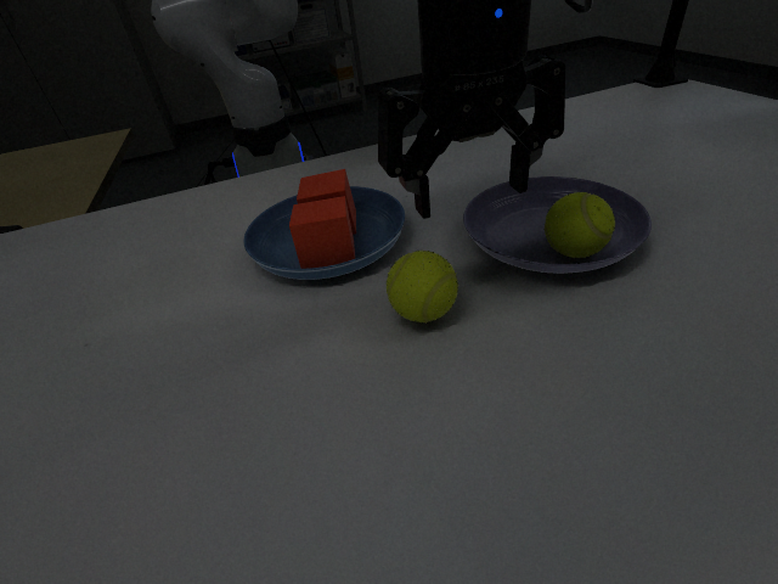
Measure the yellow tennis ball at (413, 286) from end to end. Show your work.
True size ≈ 6.6 cm
Edges: (386, 291), (458, 280)
Size in the image = √((458 - 386)² + (291 - 280)²) = 73 px
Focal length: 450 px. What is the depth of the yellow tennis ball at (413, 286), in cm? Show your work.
Distance = focal length × true size / size in the image = 450 × 6.6 / 73 = 40.7 cm
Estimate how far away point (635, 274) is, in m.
0.46
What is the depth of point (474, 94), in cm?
32.9
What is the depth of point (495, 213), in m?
0.57
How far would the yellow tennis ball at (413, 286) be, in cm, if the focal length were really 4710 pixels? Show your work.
Distance = focal length × true size / size in the image = 4710 × 6.6 / 73 = 425.8 cm
